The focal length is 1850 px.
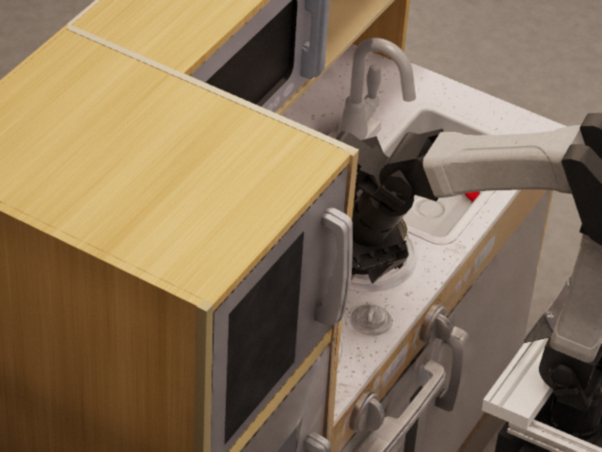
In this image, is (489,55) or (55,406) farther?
(489,55)

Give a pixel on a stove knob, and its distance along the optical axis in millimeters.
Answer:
[366,316], 2421 millimeters

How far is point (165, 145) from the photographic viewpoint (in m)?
1.98

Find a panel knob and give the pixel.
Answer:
[438, 322]

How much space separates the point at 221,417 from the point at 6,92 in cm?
42.9

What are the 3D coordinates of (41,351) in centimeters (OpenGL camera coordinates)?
(-28.1, -13.6, -200.9)

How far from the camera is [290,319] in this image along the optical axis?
2026 mm

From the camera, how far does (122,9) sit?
215.0 centimetres

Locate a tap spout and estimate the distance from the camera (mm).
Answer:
(409, 92), 2567 mm

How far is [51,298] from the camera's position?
6.363 ft

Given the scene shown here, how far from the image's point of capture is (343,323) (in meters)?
2.43

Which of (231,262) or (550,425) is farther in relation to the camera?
(550,425)

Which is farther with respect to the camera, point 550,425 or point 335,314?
point 550,425

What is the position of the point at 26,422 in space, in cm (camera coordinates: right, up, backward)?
(-31.3, -22.4, -211.3)

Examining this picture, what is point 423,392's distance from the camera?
2.52m

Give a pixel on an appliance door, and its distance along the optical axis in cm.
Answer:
[274, 323], 198.7 cm

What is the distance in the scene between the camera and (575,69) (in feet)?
12.58

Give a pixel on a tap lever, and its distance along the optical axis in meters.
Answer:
[375, 78], 2.658 meters

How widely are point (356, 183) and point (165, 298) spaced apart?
1.395ft

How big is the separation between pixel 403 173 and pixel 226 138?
24.6cm

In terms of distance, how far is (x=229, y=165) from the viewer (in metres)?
1.96

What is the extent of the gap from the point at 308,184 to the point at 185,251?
165mm
